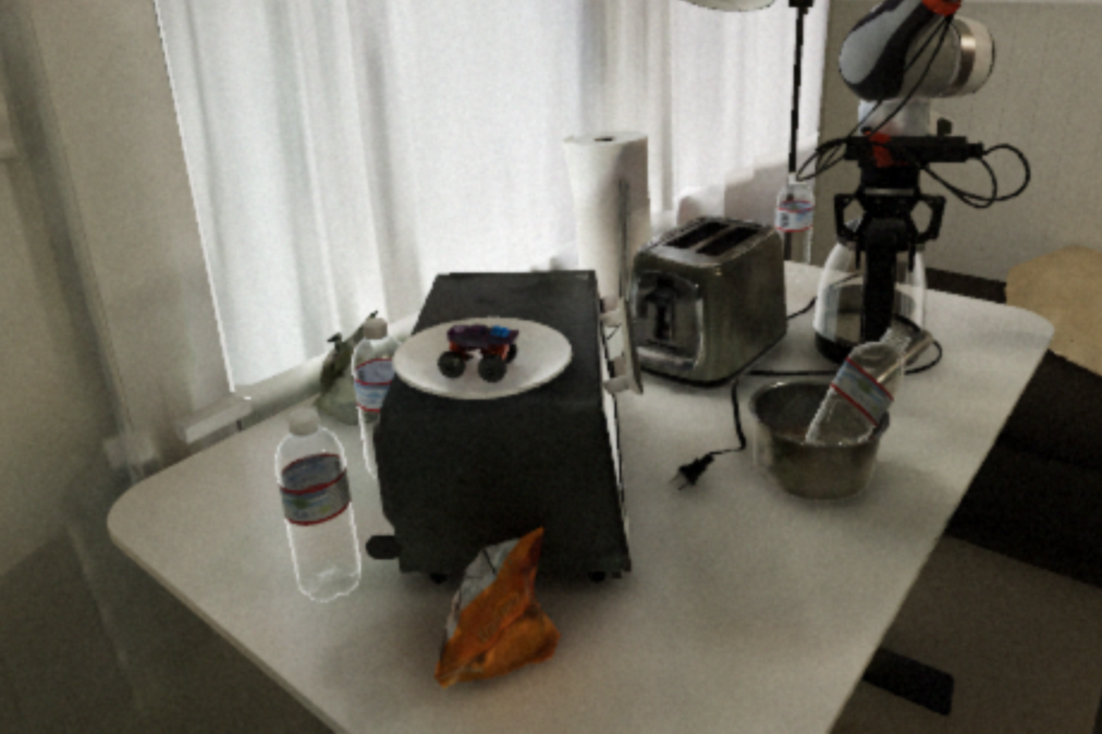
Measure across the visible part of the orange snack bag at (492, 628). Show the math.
Physical size ≈ 10.7 cm
Edge pixels: (479, 552), (501, 675)
Size in pixels = sqrt((501 - 479)^2 + (675 - 552)^2) = 125 px
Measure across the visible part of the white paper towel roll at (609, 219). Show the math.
Physical size ≈ 12.4 cm
Edge pixels: (576, 221), (649, 217)
Size in pixels = sqrt((649 - 576)^2 + (221 - 217)^2) = 73 px
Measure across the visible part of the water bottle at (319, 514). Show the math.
Physical size ≈ 6.1 cm
Edge pixels: (284, 520), (351, 509)
Size in pixels = sqrt((351 - 284)^2 + (520 - 509)^2) = 68 px
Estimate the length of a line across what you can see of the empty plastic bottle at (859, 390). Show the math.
Physical size ≈ 7.2 cm
Edge pixels: (834, 378), (890, 406)
Size in pixels = sqrt((890 - 834)^2 + (406 - 378)^2) = 63 px
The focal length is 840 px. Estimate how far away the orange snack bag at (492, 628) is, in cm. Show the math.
Distance from the camera = focal length * physical size / size in pixels = 840 * 10.7 / 125 = 71.9 cm
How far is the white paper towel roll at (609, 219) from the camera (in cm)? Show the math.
Distance from the camera = focal length * physical size / size in pixels = 840 * 12.4 / 73 = 142.7 cm
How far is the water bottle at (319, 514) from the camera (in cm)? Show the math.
Distance from the camera = focal length * physical size / size in pixels = 840 * 6.1 / 68 = 75.4 cm
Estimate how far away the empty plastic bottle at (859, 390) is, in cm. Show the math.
Distance from the camera = focal length * physical size / size in pixels = 840 * 7.2 / 63 = 96.0 cm
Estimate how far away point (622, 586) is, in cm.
82.9
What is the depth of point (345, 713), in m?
0.704
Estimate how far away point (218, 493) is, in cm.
100.2
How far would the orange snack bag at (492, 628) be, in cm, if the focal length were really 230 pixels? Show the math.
Distance from the camera = focal length * physical size / size in pixels = 230 * 10.7 / 125 = 19.7 cm
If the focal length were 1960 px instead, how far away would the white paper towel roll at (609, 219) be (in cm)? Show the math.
Distance from the camera = focal length * physical size / size in pixels = 1960 * 12.4 / 73 = 332.9 cm
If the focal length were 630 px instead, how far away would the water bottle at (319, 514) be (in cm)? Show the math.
Distance from the camera = focal length * physical size / size in pixels = 630 * 6.1 / 68 = 56.5 cm
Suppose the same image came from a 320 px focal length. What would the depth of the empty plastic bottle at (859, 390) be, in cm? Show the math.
Distance from the camera = focal length * physical size / size in pixels = 320 * 7.2 / 63 = 36.6 cm
